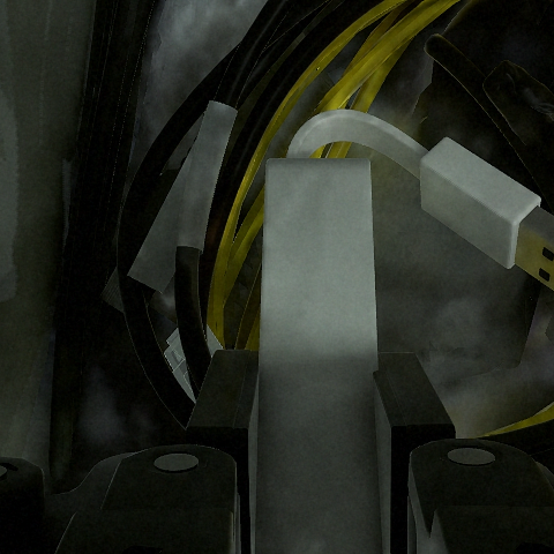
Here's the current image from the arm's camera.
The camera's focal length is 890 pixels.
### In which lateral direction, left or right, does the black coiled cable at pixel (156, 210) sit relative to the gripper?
Left.

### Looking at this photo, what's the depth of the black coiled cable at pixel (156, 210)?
21.0 cm.

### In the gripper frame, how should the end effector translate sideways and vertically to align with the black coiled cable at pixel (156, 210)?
3.6 cm to the left, then 2.2 cm up.

